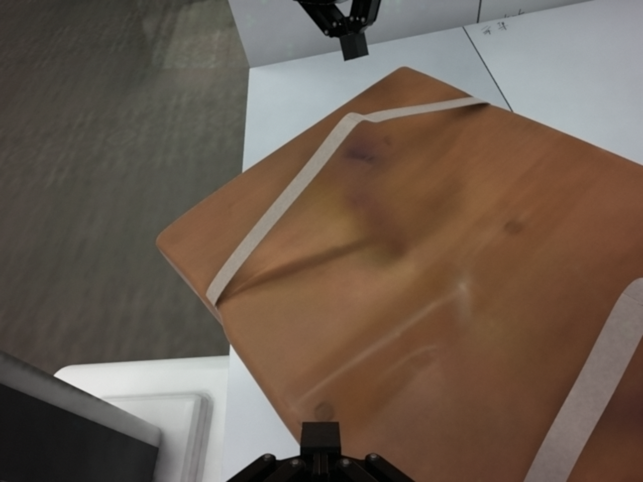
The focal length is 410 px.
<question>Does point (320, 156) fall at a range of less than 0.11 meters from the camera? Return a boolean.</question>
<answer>False</answer>
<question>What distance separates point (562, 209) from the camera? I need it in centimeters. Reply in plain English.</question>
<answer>In this image, the depth of point (562, 209) is roughly 27.2 centimeters.</answer>
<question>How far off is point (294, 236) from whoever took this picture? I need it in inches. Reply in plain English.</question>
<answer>Along the camera's viewing axis, point (294, 236) is 11.5 inches out.</answer>
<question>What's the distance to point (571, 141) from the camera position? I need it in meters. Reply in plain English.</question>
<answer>Looking through the camera, point (571, 141) is about 0.298 meters away.</answer>
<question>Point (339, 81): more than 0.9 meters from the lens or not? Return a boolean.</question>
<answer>False</answer>
